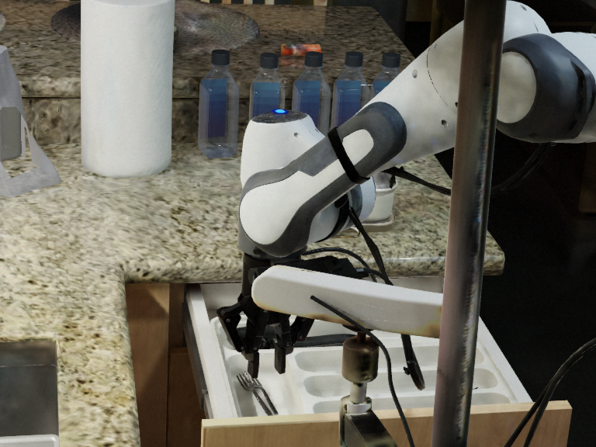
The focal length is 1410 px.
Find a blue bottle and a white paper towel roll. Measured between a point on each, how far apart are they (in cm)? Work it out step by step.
Blue bottle: pixel (221, 126), depth ≈ 234.1 cm
White paper towel roll: pixel (141, 119), depth ≈ 222.4 cm
Difference in the image plane ≈ 11.2 cm
Depth difference = 234.1 − 222.4 = 11.7 cm
Distance = √(difference in the image plane² + depth difference²) = √(11.2² + 11.7²) = 16.2 cm
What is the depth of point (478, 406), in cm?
176.8
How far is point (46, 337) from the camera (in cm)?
175.6
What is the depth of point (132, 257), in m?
1.99
